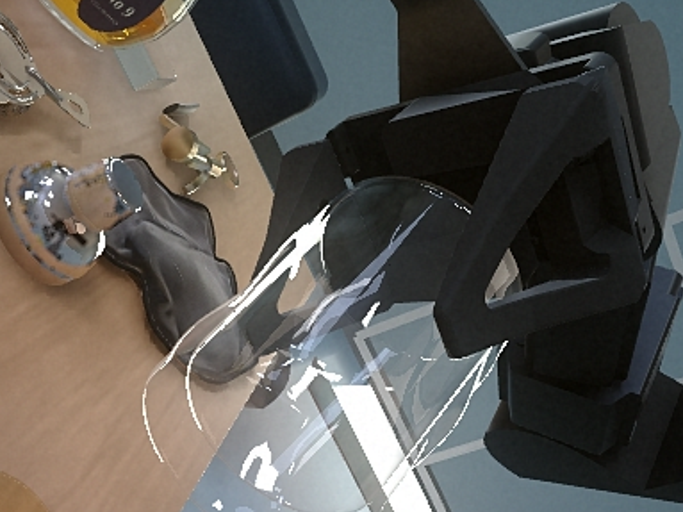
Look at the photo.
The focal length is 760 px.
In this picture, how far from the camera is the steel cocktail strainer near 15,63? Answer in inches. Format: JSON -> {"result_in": 21.2}
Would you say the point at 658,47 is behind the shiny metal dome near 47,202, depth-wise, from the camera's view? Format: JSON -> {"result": false}
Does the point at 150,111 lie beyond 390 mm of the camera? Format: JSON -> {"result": true}
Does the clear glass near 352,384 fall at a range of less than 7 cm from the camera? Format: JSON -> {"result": false}
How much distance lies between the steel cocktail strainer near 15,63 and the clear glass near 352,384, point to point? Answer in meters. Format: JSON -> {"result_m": 0.478}
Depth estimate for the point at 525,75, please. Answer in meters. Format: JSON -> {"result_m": 0.242}
